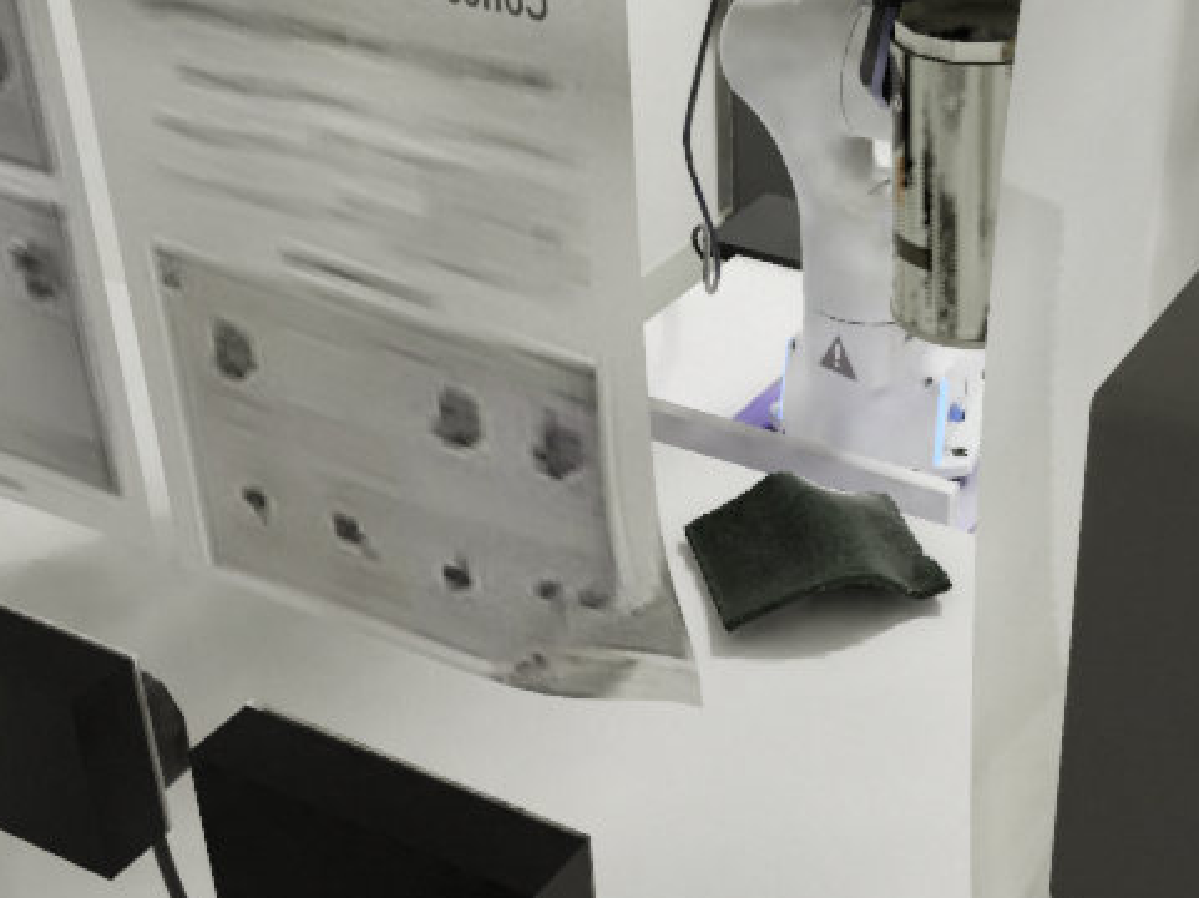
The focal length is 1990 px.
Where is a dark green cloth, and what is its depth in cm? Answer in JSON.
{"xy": [821, 532], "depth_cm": 120.1}
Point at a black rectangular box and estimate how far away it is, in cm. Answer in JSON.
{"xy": [444, 856], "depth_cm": 65.1}
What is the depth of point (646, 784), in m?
1.058
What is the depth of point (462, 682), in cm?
113.5
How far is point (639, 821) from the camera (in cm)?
103.3
